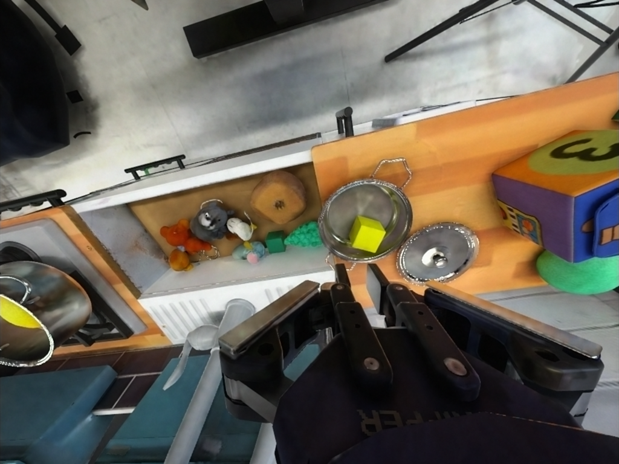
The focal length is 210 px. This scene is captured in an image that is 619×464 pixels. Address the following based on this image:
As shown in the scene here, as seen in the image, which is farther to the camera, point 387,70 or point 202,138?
point 202,138

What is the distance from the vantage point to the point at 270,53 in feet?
2.075

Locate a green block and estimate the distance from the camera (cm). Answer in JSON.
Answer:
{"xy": [275, 245], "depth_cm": 36.6}

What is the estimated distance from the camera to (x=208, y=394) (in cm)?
22.7

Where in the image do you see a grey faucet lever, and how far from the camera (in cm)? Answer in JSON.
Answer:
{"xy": [205, 341], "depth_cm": 28.5}

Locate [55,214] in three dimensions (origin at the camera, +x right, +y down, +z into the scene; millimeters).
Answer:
(-327, -23, 270)

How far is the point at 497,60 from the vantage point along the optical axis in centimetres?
62.1

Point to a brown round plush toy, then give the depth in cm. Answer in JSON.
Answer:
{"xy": [282, 193], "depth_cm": 27.7}

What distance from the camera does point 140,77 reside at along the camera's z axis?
2.208 ft

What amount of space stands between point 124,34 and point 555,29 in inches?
48.84

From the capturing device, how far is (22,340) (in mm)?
282

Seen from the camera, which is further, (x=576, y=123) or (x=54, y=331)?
(x=54, y=331)

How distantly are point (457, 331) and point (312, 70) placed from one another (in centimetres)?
77.6

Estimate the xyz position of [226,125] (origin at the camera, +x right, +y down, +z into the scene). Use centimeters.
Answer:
(-29.0, -37.3, 73.0)

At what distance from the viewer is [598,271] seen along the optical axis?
0.216 meters

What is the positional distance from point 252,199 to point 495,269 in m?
0.344

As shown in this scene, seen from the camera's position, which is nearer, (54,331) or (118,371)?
(54,331)

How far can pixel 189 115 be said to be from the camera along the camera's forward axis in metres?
0.719

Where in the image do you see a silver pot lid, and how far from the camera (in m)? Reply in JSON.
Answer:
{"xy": [420, 255], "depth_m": 0.271}

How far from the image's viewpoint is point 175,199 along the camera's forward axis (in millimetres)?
347

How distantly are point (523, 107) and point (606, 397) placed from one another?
27.3 centimetres

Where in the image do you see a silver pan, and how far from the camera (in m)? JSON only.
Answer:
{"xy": [384, 196], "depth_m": 0.239}
